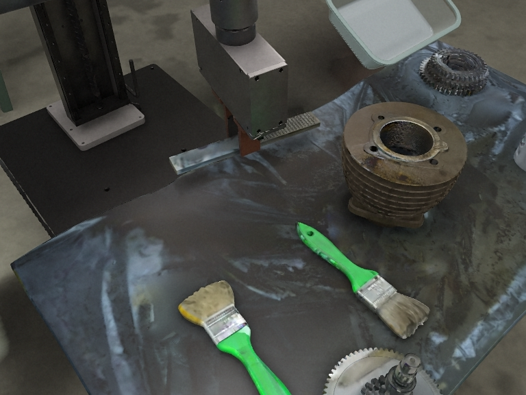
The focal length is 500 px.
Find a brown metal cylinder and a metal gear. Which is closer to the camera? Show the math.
Brown metal cylinder: at (412, 153), depth: about 57.8 cm
Metal gear: at (481, 66), depth: about 77.8 cm
Depths: 57.8 < 77.8
Closer to the camera: brown metal cylinder
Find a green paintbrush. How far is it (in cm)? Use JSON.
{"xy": [202, 312], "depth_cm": 50.0}
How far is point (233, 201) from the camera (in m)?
0.617
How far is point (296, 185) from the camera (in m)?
0.638
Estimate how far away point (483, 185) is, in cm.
64.5
